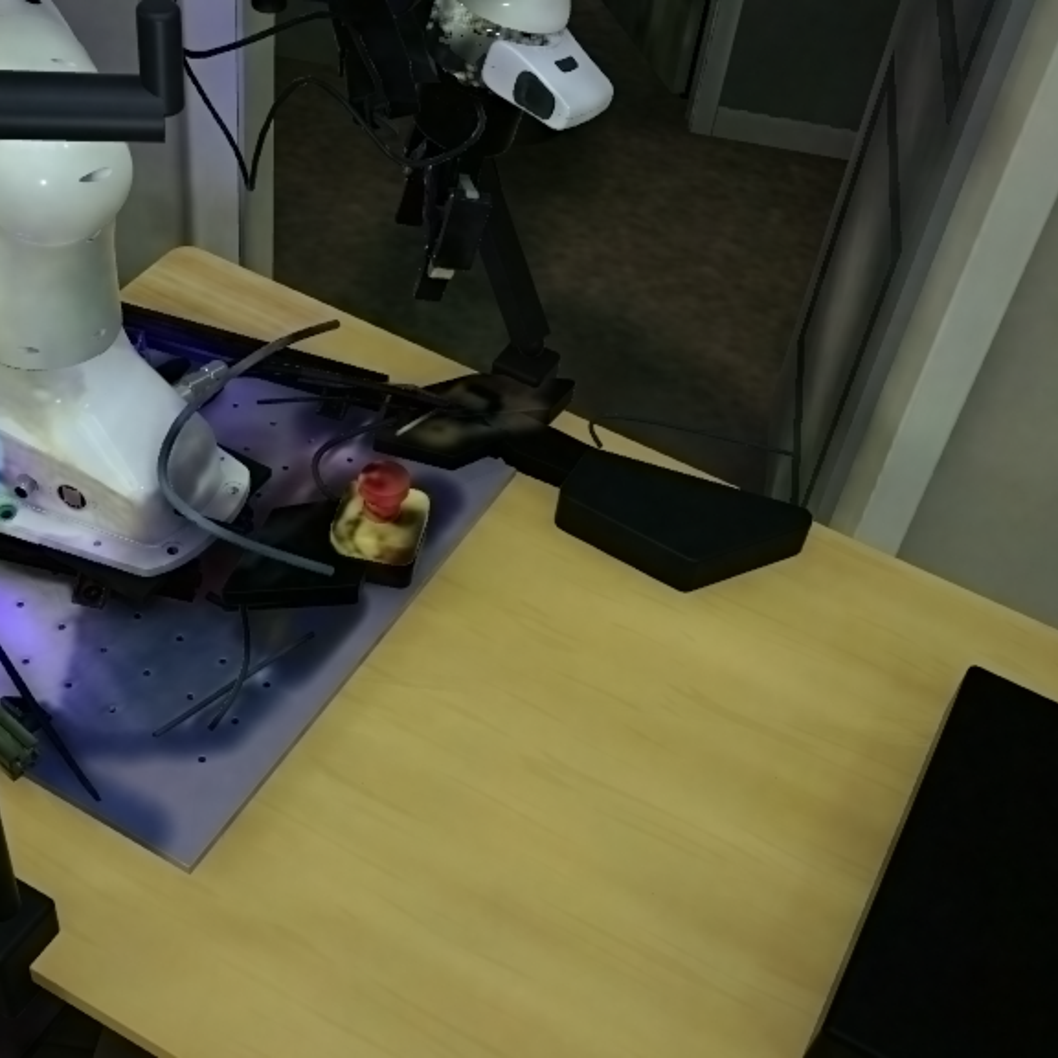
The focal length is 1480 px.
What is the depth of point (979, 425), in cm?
181.0
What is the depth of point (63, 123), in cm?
54.1
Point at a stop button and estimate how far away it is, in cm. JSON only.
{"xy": [399, 518], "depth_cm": 118.3}
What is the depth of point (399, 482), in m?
1.154
